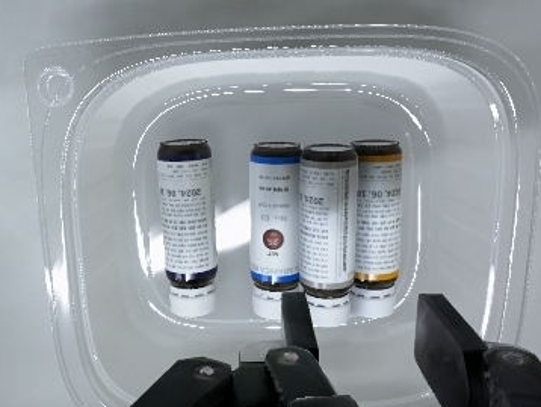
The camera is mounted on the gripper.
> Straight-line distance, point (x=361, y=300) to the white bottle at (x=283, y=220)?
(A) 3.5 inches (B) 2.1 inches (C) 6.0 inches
B
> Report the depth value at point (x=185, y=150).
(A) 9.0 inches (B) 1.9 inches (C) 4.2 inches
A
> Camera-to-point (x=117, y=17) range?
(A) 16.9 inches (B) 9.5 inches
B
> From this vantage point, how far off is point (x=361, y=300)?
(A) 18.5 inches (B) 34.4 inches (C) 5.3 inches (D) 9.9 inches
D
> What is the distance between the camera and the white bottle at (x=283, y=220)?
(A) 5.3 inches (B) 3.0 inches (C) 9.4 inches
C
